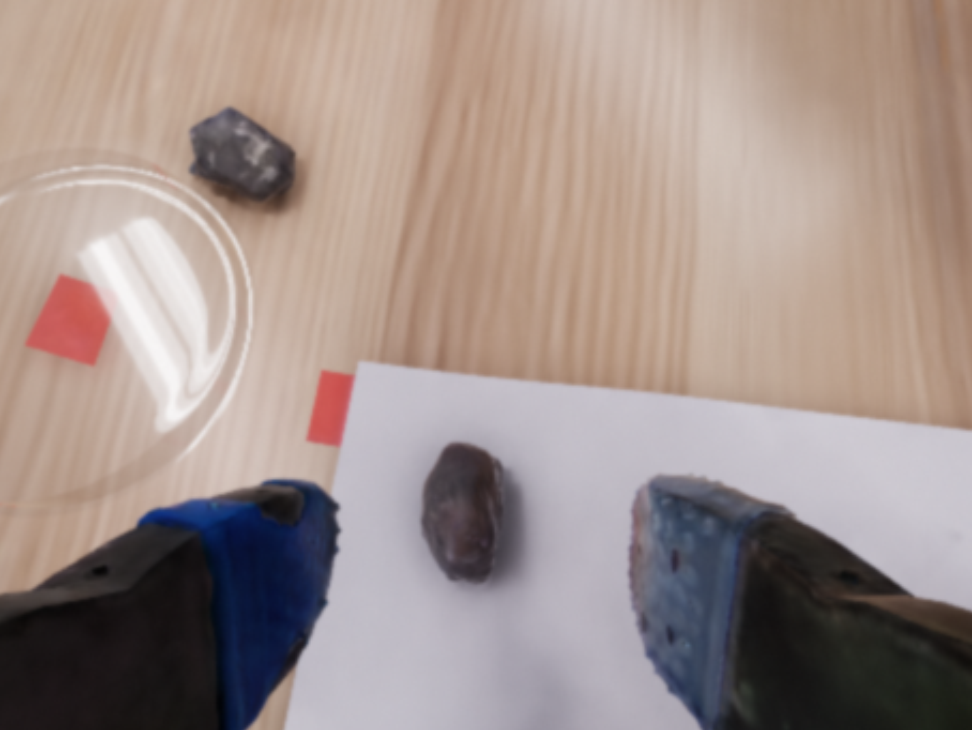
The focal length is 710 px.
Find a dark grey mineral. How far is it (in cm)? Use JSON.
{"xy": [270, 163], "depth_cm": 19.2}
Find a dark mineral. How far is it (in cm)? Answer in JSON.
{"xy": [454, 482], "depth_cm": 15.2}
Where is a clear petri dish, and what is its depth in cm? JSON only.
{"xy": [24, 266], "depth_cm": 19.1}
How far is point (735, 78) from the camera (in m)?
0.211
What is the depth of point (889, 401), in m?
0.180
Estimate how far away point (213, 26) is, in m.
0.220
